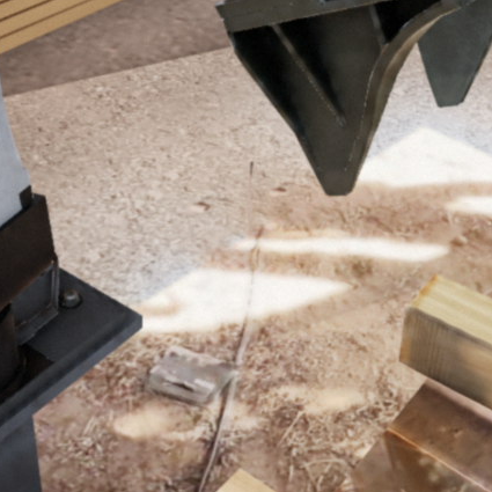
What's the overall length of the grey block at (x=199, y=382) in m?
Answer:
I make the grey block at (x=199, y=382) about 0.105 m.
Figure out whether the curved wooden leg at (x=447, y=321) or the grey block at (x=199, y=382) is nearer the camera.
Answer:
The curved wooden leg is closest.
